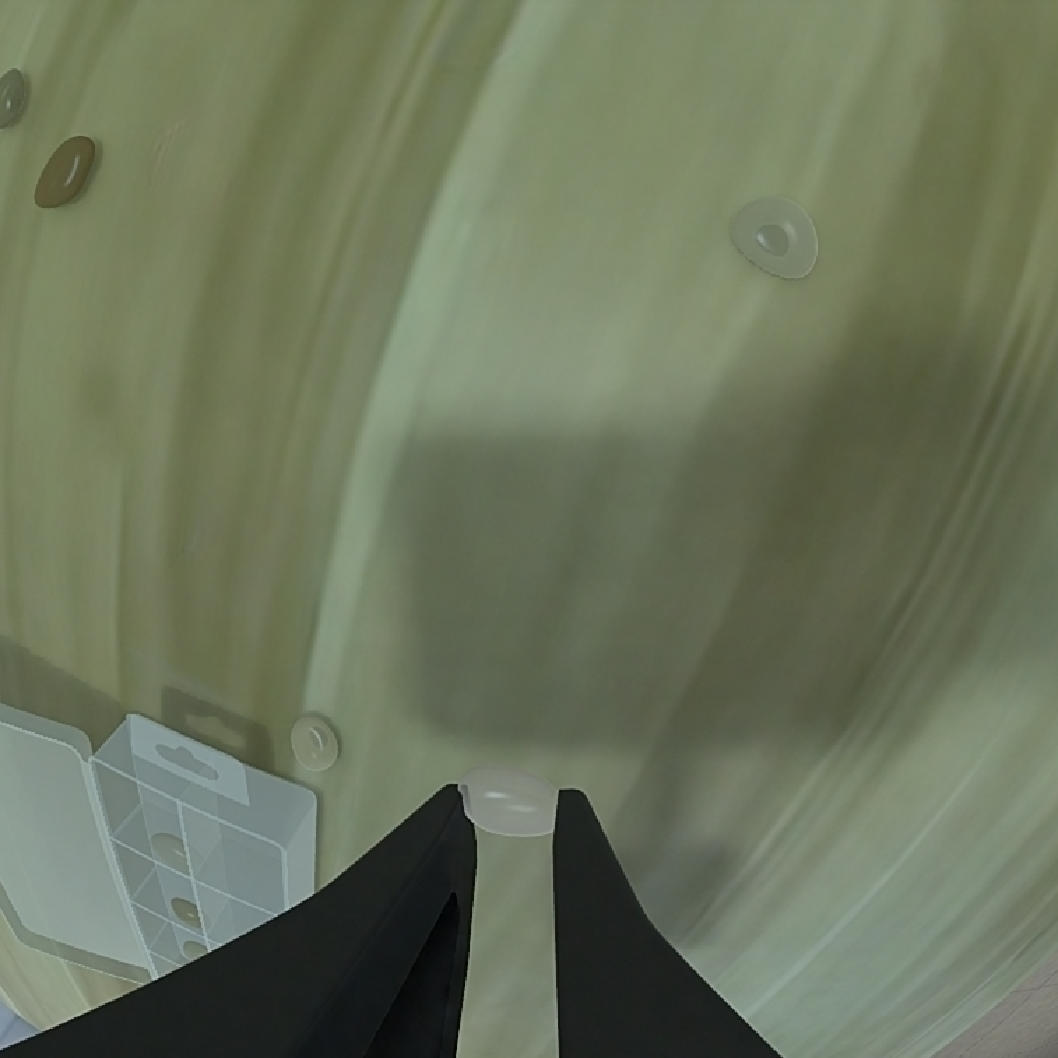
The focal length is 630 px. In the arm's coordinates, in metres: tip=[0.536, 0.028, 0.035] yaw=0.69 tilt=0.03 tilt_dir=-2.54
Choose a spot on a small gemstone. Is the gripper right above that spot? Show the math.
Small gemstone: at (315, 734)
Going straight down, the gripper lands at: (546, 647)
Gap right in the image ≈ -0.055 m
Gap up in the image ≈ -0.023 m
Image right, in the arm's axes = (cos(yaw), sin(yaw)) = (cos(0.69), sin(0.69)) = (0.771, 0.637)
Image up, in the arm's axes = (-sin(yaw), cos(yaw)) = (-0.637, 0.771)
Move = gap right · image right + gap up · image up = -0.055 · (0.771, 0.637) + (-0.023) · (-0.637, 0.771) = (-0.028, -0.053) m
Goal = tip + move = (0.536, 0.028) + (-0.028, -0.053) = (0.508, -0.025) m
Length of the move = √((-0.028)² + (-0.053)²) = 0.060 m
Lined up (within 0.02 m)? 0.060 ≥ 0.02, so no
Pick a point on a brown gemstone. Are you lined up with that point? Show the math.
Brown gemstone: at (69, 162)
Going straight down, the gripper lands at: (546, 647)
Gap right in the image ≈ -0.107 m
Gap up in the image ≈ 0.113 m
Image right, in the arm's axes = (cos(yaw), sin(yaw)) = (cos(0.69), sin(0.69)) = (0.771, 0.637)
Image up, in the arm's axes = (-sin(yaw), cos(yaw)) = (-0.637, 0.771)
Move = gap right · image right + gap up · image up = -0.107 · (0.771, 0.637) + 0.113 · (-0.637, 0.771) = (-0.154, 0.019) m
Goal = tip + move = (0.536, 0.028) + (-0.154, 0.019) = (0.382, 0.047) m
Length of the move = √((-0.154)² + 0.019²) = 0.155 m
Lined up (within 0.02 m)? 0.155 ≥ 0.02, so no
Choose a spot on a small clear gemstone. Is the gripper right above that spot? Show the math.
Small clear gemstone: at (777, 224)
Going straight down, the gripper lands at: (546, 647)
Gap right in the image ≈ 0.041 m
Gap up in the image ≈ 0.083 m
Image right, in the arm's axes = (cos(yaw), sin(yaw)) = (cos(0.69), sin(0.69)) = (0.771, 0.637)
Image up, in the arm's axes = (-sin(yaw), cos(yaw)) = (-0.637, 0.771)
Move = gap right · image right + gap up · image up = 0.041 · (0.771, 0.637) + 0.083 · (-0.637, 0.771) = (-0.021, 0.090) m
Goal = tip + move = (0.536, 0.028) + (-0.021, 0.090) = (0.515, 0.118) m
Length of the move = √((-0.021)² + 0.090²) = 0.092 m
Lined up (within 0.02 m)? 0.092 ≥ 0.02, so no
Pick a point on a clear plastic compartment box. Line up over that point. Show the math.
Clear plastic compartment box: at (58, 858)
Going straight down, the gripper lands at: (546, 647)
Gap right in the image ≈ -0.171 m
Gap up in the image ≈ -0.086 m
Image right, in the arm's axes = (cos(yaw), sin(yaw)) = (cos(0.69), sin(0.69)) = (0.771, 0.637)
Image up, in the arm's axes = (-sin(yaw), cos(yaw)) = (-0.637, 0.771)
Move = gap right · image right + gap up · image up = -0.171 · (0.771, 0.637) + (-0.086) · (-0.637, 0.771) = (-0.077, -0.175) m
Goal = tip + move = (0.536, 0.028) + (-0.077, -0.175) = (0.459, -0.147) m
Length of the move = √((-0.077)² + (-0.175)²) = 0.191 m
Lined up before moving (within 0.02 m)? 0.191 ≥ 0.02, so no
